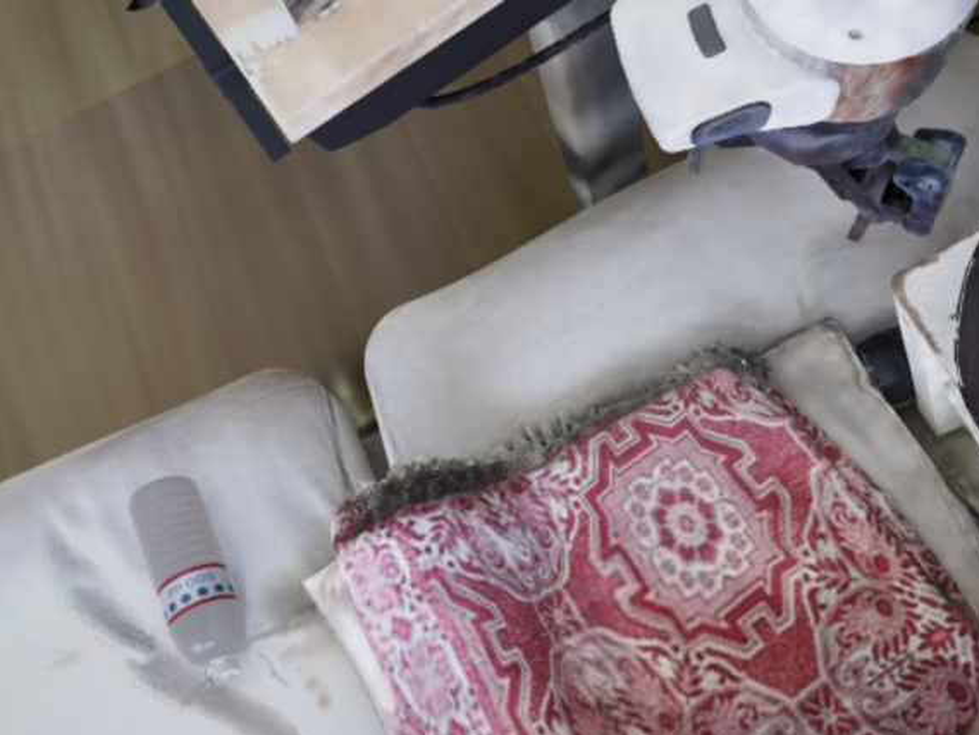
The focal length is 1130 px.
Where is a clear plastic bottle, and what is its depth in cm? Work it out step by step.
Location: (202, 625)
Endpoints: (154, 480), (219, 657)
Apparent span = √((219 - 154)² + (657 - 480)²) = 189 px
Physical span ≈ 17.4 cm
Depth = focal length × physical span / apparent span = 1130 × 17.4 / 189 = 104.0 cm
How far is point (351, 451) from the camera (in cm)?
115.9
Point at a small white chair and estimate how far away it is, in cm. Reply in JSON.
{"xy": [919, 283], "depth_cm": 75.4}
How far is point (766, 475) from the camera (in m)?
0.873
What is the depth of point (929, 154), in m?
0.505
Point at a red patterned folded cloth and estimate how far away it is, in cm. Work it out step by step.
Location: (678, 506)
Endpoints: (400, 708), (901, 513)
Apparent span = √((901 - 400)² + (708 - 513)²) = 538 px
Physical span ≈ 40.2 cm
Depth = focal length × physical span / apparent span = 1130 × 40.2 / 538 = 84.4 cm
